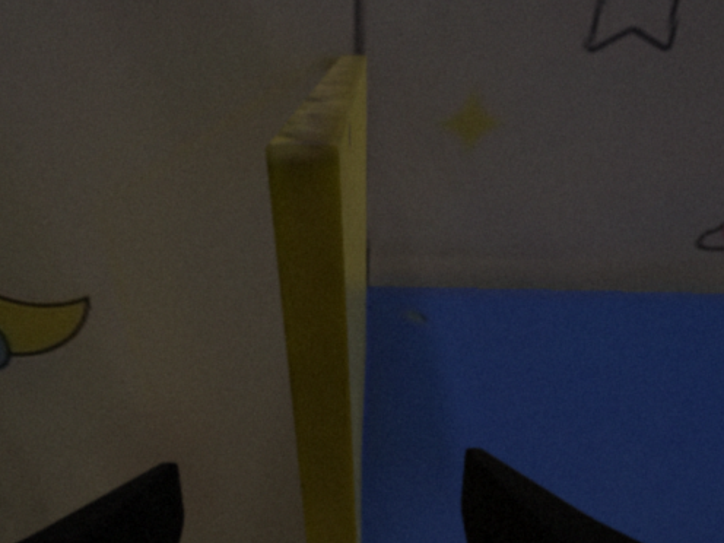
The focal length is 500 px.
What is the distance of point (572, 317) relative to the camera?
0.965 ft

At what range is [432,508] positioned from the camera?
0.589 feet

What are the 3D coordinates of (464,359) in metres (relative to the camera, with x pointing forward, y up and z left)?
(0.256, -0.045, -0.052)

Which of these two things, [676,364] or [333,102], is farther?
[676,364]

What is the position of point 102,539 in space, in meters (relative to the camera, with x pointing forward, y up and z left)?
(0.065, -0.035, 0.034)

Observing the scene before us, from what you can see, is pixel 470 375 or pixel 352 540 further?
pixel 470 375

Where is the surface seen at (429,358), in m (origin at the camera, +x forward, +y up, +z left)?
(0.257, -0.045, -0.035)

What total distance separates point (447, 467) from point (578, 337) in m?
0.124

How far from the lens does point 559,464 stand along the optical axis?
0.652 ft

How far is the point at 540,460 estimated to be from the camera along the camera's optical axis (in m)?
0.200

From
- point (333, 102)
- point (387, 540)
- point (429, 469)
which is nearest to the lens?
point (333, 102)

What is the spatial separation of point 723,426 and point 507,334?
101 millimetres

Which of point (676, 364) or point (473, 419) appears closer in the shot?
point (473, 419)

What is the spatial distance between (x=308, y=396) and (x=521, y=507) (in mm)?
56

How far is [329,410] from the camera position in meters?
0.111

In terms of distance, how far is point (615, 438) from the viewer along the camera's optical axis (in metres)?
0.212

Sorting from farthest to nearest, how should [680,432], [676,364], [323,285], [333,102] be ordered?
1. [676,364]
2. [680,432]
3. [333,102]
4. [323,285]

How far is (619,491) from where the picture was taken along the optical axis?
0.189 metres

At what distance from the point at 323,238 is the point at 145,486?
5.1 centimetres

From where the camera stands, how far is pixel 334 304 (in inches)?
3.96

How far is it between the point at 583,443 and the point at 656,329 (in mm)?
113

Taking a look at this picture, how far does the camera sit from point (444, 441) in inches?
8.17

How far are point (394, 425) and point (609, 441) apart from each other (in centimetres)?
8.9
